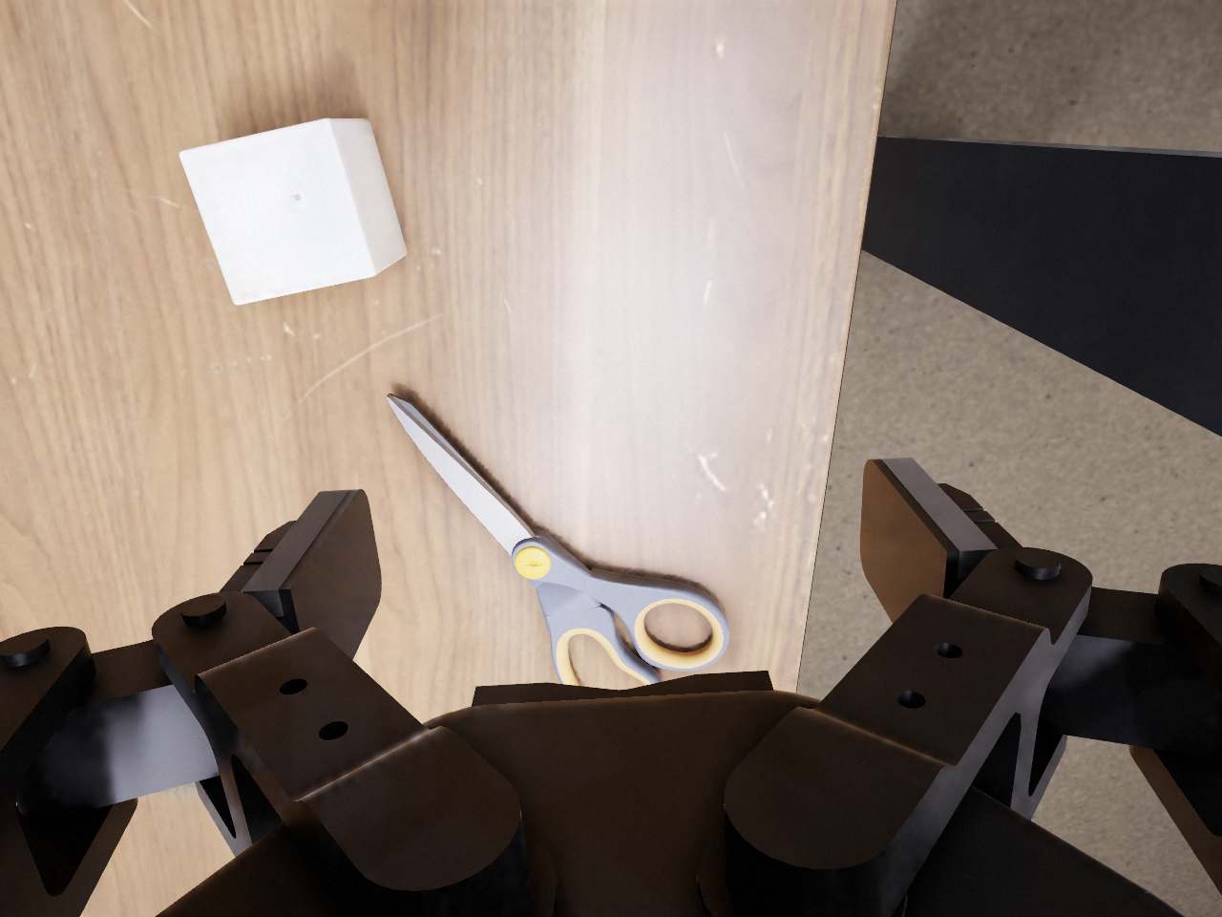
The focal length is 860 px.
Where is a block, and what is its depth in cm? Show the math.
Location: (313, 181)
Edge pixels: (206, 229), (389, 188)
Apparent size = √((389 - 206)² + (229 - 188)²) = 188 px
Actual size ≈ 7.0 cm
Depth = focal length · actual size / apparent size = 860 · 7.0 / 188 = 32.0 cm
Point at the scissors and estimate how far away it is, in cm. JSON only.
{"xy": [590, 604], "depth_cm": 40.1}
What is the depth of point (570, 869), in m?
0.066
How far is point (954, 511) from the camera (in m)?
0.121
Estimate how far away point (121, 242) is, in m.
0.354
